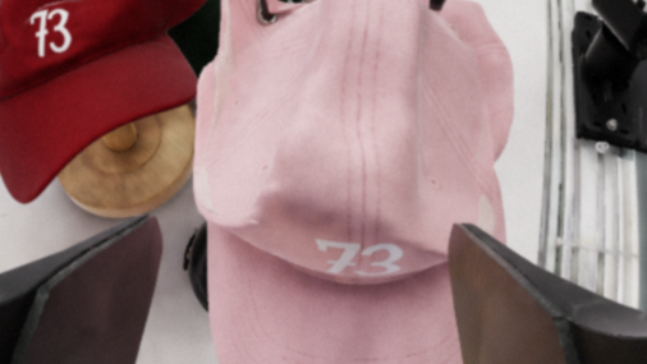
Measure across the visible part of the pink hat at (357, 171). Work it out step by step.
Physical size ≈ 12.6 cm
Edge pixels: (193, 163), (497, 178)
Apparent size = √((497 − 193)² + (178 − 163)²) = 304 px
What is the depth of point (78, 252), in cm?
10.6
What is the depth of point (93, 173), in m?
0.513
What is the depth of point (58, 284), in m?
0.089
